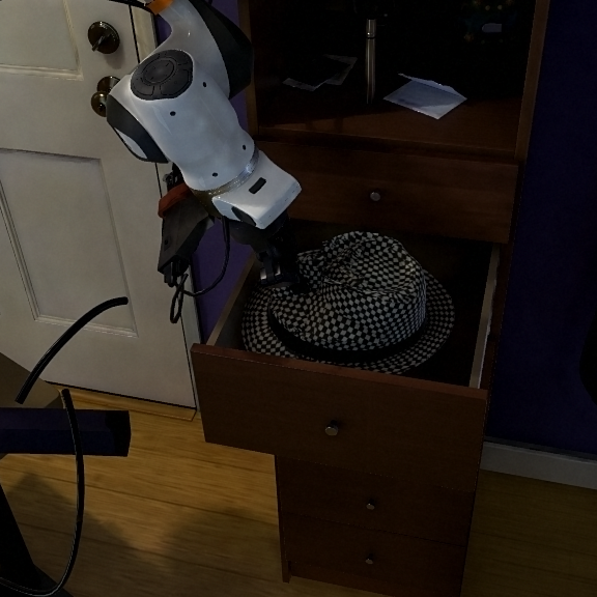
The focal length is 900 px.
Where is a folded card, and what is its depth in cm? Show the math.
Pixel: (431, 104)
Edges: (420, 111), (431, 80)
Span in the image = √((431 − 420)² + (111 − 80)²) = 33 px
Actual span ≈ 4.4 cm
Distance from the camera = focal length × actual span ÷ span in the image = 900 × 4.4 ÷ 33 = 120.0 cm
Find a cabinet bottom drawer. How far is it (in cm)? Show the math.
Pixel: (363, 547)
Edges: (284, 537), (462, 571)
Span in the image = √((462 − 284)² + (571 − 537)²) = 181 px
Actual span ≈ 35.2 cm
Distance from the camera = focal length × actual span ÷ span in the image = 900 × 35.2 ÷ 181 = 175.0 cm
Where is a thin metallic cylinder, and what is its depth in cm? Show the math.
Pixel: (371, 25)
Edges: (369, 103), (371, 15)
Span in the image = √((371 − 369)² + (103 − 15)²) = 88 px
Actual span ≈ 12.3 cm
Distance from the camera = focal length × actual span ÷ span in the image = 900 × 12.3 ÷ 88 = 125.8 cm
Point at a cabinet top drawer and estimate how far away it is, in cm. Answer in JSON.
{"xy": [471, 210], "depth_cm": 118.7}
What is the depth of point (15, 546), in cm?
168.7
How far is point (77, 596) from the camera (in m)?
1.94
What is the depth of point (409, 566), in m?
1.76
